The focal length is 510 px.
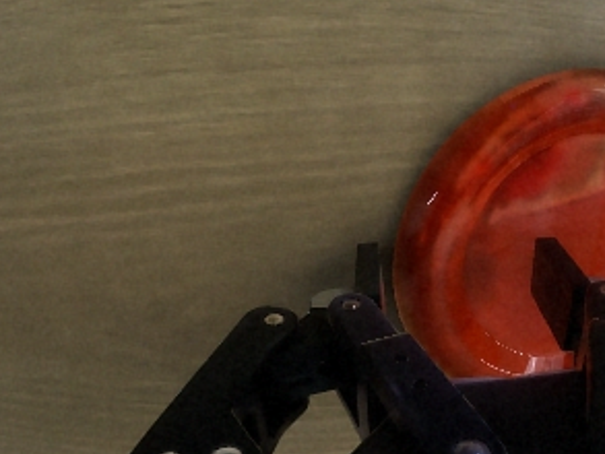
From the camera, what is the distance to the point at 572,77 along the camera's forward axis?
145 millimetres

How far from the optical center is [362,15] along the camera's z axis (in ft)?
0.475

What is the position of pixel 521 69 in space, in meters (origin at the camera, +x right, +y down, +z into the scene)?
(0.071, -0.052, 0.150)

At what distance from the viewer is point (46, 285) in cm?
17.7

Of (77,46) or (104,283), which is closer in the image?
(77,46)

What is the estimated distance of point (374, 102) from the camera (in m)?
0.155

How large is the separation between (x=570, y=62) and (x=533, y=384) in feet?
0.383

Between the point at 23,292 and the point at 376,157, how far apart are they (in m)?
0.143

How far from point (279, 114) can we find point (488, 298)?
0.329ft

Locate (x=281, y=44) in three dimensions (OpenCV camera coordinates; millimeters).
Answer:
(-7, -55, 148)

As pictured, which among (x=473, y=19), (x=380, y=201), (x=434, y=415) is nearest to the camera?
(x=434, y=415)

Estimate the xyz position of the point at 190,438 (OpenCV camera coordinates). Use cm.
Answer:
(-2.0, 3.7, 8.2)

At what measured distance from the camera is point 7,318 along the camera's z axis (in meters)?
0.183

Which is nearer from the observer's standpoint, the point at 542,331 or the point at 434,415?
the point at 434,415

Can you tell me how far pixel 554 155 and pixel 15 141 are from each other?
0.188 meters

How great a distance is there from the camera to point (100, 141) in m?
0.158

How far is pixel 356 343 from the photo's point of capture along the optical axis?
105 mm

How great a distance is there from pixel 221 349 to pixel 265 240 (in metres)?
0.068

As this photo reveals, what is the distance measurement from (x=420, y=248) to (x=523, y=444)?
0.094 m

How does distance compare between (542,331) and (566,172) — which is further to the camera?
(542,331)

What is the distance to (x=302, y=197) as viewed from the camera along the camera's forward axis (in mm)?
166

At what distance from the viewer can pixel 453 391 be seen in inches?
3.20

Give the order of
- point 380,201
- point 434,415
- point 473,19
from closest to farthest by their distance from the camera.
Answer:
1. point 434,415
2. point 473,19
3. point 380,201
